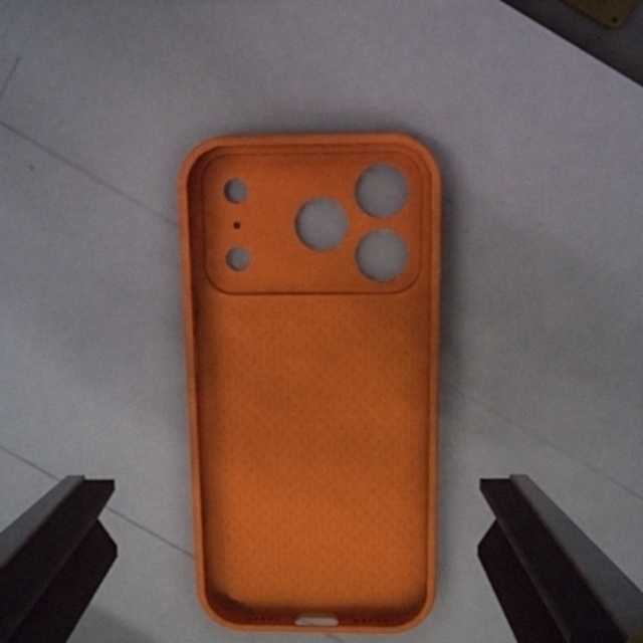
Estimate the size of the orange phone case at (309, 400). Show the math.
Real size ≈ 15.8 cm
Opposite edges: (309, 133), (309, 632)
Size in pixels = 632 − 133 = 499 px
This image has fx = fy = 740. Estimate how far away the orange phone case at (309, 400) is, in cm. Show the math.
Depth = focal length × real size / size in pixels = 740 × 15.8 / 499 = 23.4 cm
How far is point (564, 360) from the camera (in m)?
0.226
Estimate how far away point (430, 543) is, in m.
0.225
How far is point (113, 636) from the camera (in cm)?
24.8
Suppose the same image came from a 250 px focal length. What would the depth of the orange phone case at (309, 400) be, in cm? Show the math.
Depth = focal length × real size / size in pixels = 250 × 15.8 / 499 = 7.9 cm
